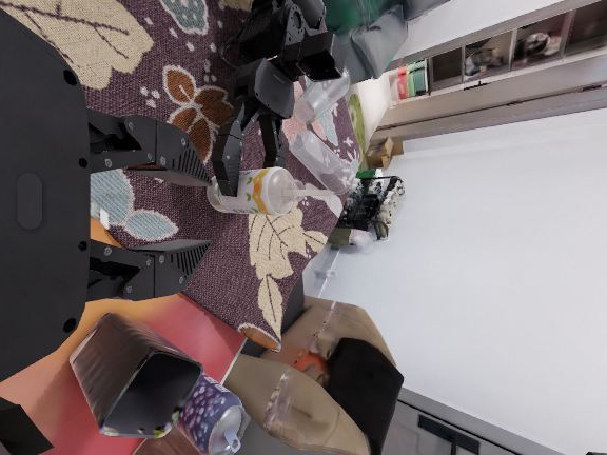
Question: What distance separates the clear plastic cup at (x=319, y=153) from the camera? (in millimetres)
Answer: 521

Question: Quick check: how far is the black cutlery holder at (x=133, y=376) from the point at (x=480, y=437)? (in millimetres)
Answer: 1577

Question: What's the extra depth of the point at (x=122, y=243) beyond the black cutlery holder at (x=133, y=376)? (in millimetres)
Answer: 83

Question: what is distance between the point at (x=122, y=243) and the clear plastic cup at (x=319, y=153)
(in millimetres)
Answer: 396

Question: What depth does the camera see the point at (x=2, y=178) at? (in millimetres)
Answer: 47

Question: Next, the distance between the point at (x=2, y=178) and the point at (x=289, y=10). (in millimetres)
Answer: 388

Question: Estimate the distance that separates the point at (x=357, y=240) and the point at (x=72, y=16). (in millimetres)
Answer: 1962

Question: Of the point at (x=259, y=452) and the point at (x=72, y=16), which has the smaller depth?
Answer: point at (x=72, y=16)

